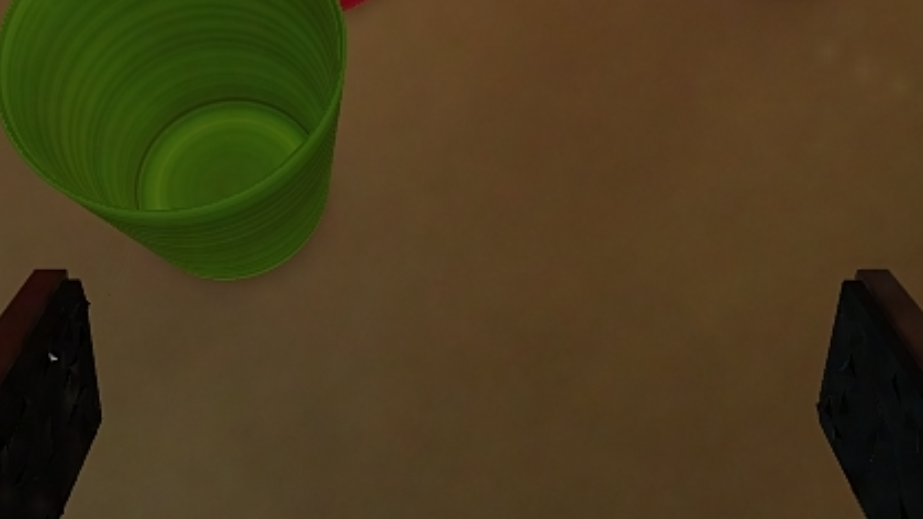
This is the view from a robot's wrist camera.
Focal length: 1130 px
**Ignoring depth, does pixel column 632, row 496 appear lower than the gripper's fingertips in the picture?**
Yes.

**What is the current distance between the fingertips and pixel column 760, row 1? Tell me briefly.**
9.0 in in a straight line.

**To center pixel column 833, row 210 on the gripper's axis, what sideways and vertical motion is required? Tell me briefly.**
It's 4.3 in right and 2.4 in down.

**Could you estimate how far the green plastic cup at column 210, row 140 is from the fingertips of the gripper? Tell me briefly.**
I'd put it at 7.5 in.

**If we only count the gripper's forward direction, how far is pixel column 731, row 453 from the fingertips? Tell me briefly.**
About 4.3 in.

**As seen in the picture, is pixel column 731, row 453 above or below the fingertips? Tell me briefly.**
In the picture, pixel column 731, row 453 is below the fingertips.

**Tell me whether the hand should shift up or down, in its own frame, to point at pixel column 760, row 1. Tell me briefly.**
You'd move down.

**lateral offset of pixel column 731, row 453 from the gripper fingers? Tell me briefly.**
Something like 2.9 in right.

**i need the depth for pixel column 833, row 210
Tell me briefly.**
About 12.4 in.

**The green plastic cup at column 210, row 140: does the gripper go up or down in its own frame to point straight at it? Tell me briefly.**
Go down.

